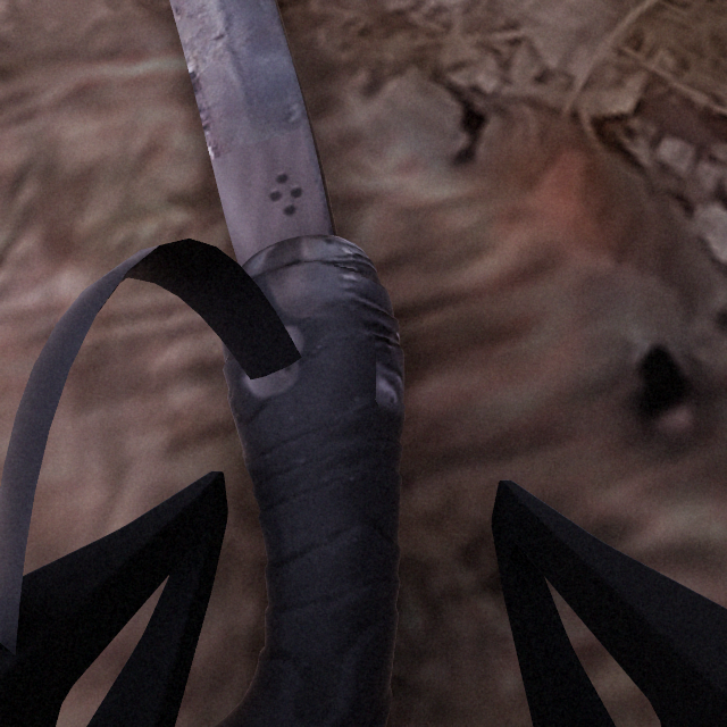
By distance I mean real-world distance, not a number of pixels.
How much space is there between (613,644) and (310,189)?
120mm

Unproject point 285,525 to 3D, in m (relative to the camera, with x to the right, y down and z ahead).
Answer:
(-0.016, 0.033, 0.096)

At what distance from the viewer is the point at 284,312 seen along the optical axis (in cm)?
10.1

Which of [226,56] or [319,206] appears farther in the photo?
[226,56]

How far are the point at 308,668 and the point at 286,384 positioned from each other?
2.12 inches

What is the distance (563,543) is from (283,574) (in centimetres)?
5.3

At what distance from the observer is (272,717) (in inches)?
3.45

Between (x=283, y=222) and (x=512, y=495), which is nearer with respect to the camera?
(x=512, y=495)

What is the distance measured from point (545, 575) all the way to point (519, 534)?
0.041ft

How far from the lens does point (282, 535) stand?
0.317 feet

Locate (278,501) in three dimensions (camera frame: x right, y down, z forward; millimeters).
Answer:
(-17, 28, 97)

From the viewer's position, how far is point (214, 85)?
0.485 ft

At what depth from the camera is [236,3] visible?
0.512 feet

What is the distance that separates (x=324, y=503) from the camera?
94mm

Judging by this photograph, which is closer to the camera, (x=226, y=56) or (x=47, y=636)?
(x=47, y=636)

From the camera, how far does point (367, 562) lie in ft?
0.311

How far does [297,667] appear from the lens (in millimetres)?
89
